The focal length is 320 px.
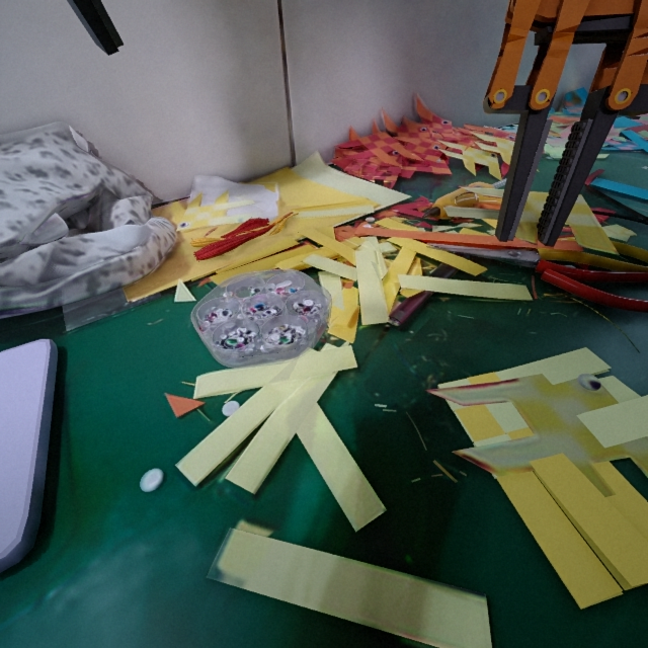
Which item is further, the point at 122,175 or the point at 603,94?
the point at 122,175

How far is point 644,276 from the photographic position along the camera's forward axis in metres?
0.258

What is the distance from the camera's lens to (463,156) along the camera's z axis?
0.512 meters

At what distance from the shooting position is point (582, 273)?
262 millimetres

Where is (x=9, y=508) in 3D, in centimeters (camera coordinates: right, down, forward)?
(-14.1, 8.3, 14.3)

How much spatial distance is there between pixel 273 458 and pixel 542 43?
0.832 ft

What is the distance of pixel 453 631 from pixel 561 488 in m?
0.078

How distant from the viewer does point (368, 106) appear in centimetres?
54.3

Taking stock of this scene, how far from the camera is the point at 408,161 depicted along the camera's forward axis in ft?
1.703

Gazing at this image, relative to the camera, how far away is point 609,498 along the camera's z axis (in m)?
0.141

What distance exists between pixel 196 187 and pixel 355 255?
293 mm

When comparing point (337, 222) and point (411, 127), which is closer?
point (337, 222)

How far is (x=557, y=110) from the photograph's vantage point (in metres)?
0.817

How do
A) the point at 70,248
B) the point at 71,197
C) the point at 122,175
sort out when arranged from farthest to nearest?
the point at 122,175
the point at 71,197
the point at 70,248

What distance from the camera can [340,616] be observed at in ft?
0.383

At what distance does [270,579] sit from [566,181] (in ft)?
0.785

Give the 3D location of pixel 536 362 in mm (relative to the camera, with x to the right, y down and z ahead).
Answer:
(135, 25, 202)

